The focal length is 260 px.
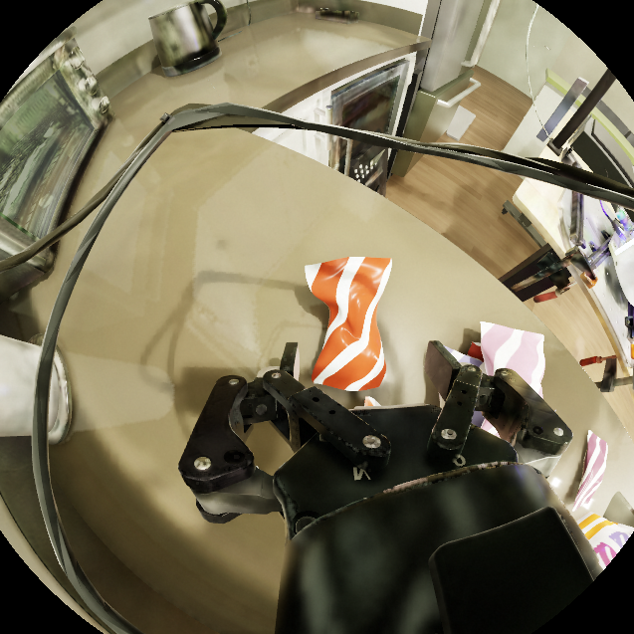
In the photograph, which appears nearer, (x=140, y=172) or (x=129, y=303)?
(x=129, y=303)

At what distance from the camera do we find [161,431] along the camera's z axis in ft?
0.74

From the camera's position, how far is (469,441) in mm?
73

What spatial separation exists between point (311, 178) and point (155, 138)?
9.95 inches

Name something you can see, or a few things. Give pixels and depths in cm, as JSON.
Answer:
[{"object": "cylinder", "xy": [63, 419], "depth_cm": 21.0}, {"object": "electric kettle", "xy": [198, 45], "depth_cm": 35.4}]

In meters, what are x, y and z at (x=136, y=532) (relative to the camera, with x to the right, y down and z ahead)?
(-0.220, 0.264, 0.190)

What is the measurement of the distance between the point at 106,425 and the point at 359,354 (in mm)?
301

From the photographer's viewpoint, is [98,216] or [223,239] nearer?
[98,216]

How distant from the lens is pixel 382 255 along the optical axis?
10.66 inches

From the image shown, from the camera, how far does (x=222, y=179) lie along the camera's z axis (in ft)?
0.99

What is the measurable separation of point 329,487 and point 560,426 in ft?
0.30

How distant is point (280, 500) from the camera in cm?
6.0

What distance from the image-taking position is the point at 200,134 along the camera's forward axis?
332 millimetres

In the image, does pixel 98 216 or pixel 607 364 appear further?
pixel 607 364

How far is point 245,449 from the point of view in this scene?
0.235 ft

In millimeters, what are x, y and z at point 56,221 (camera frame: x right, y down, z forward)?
(-445, -163, 270)

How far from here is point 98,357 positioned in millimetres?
244

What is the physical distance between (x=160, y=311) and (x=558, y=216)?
0.73 m
